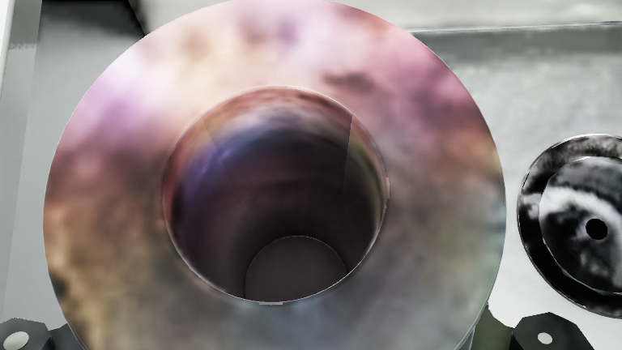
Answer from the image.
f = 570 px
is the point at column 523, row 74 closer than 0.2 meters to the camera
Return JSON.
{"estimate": false}
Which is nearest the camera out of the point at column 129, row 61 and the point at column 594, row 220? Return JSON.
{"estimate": "point at column 129, row 61"}
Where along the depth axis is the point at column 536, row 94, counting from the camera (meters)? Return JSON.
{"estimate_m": 0.370}
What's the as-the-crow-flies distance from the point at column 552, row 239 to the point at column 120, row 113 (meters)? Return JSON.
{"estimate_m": 0.315}
